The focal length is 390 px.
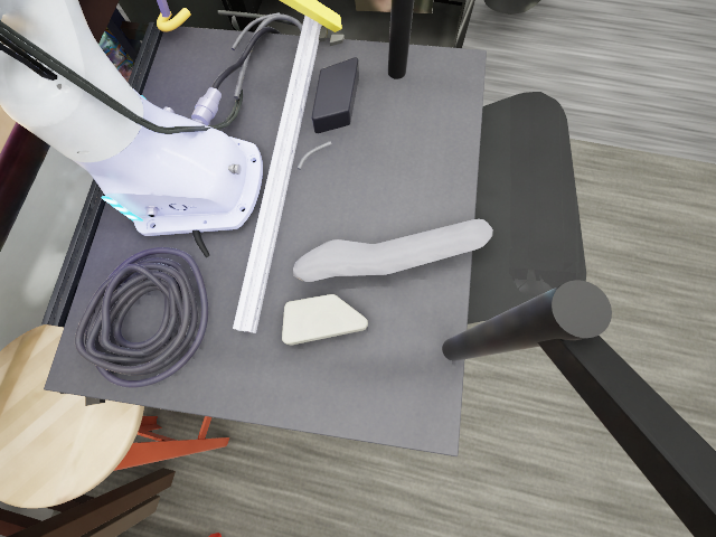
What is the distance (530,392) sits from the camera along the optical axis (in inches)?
53.98

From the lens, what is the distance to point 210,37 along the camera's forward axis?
0.670m

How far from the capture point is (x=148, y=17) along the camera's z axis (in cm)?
162.4

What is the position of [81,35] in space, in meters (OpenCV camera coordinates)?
(-0.252, -0.212, 0.356)

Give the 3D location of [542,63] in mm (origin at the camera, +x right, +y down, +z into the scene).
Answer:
(831, -927, 1762)

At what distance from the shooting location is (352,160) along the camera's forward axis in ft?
1.954

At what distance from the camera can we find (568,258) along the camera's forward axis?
0.548 m

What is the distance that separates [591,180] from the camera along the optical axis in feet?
5.223

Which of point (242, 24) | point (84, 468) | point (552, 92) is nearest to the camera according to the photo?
point (84, 468)

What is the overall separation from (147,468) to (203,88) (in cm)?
129.1

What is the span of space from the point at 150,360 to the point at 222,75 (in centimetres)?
41.9

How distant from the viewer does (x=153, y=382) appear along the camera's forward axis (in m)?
0.513

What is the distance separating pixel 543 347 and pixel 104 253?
0.596 metres

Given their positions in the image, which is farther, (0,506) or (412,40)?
(412,40)

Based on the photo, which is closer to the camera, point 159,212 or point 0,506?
point 159,212

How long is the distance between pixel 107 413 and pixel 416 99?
0.781 m

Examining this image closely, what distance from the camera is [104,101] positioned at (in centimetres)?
38.2
